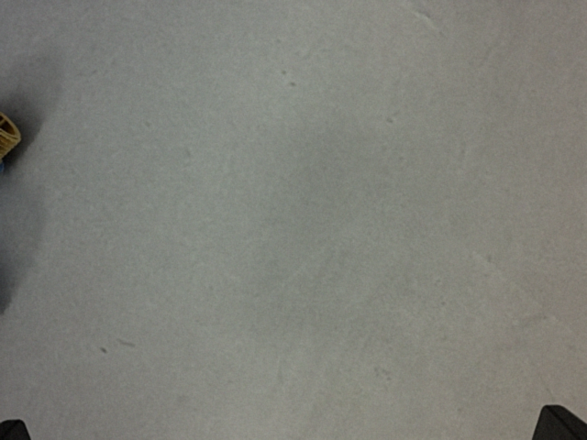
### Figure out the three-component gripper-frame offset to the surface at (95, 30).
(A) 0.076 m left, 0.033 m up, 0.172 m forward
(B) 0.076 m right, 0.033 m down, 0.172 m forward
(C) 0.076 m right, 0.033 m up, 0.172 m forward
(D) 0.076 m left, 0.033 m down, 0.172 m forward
(A)

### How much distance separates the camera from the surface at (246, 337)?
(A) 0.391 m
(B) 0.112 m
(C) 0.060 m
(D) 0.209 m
(D)

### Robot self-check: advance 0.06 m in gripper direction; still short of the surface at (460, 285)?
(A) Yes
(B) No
(A)

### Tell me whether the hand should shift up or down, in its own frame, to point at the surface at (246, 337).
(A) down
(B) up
(A)

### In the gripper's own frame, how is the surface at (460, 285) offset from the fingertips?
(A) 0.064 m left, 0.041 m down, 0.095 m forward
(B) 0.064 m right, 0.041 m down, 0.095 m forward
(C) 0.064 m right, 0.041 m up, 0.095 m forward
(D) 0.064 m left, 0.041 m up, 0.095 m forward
(B)

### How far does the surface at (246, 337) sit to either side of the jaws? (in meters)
0.015 m left

